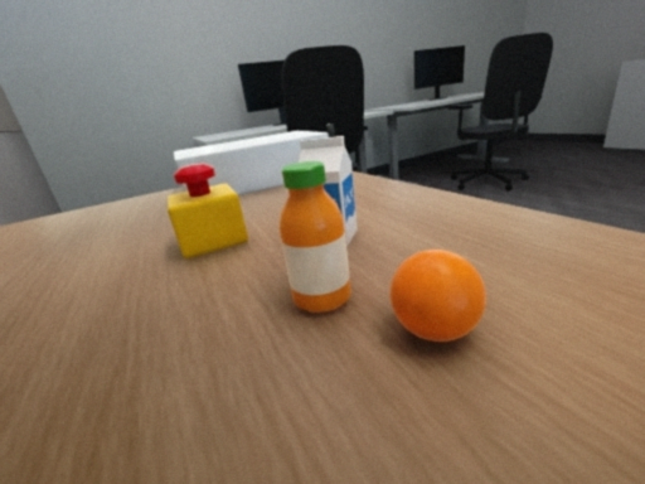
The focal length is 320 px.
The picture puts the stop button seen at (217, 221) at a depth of 12.7 inches.
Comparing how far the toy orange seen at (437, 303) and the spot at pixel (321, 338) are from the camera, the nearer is the toy orange seen at (437, 303).
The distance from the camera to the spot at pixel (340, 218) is 7.8 inches.
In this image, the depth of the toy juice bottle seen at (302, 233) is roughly 7.4 inches.
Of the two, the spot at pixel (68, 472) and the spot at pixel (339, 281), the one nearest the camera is the spot at pixel (68, 472).
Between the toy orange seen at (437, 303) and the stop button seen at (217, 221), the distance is 9.4 inches.
